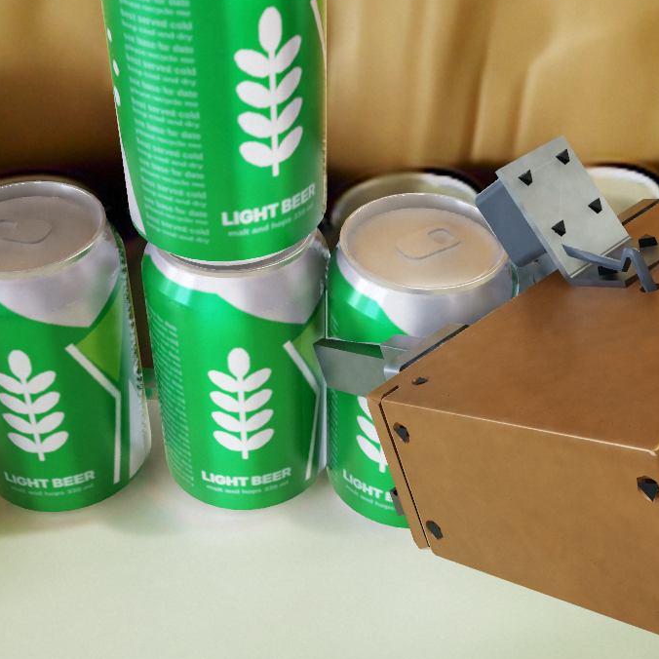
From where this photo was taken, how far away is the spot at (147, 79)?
276mm
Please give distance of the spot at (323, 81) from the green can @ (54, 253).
103mm
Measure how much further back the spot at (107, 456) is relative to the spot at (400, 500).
114mm
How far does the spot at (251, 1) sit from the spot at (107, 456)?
181mm
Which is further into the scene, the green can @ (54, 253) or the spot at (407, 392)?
The green can @ (54, 253)
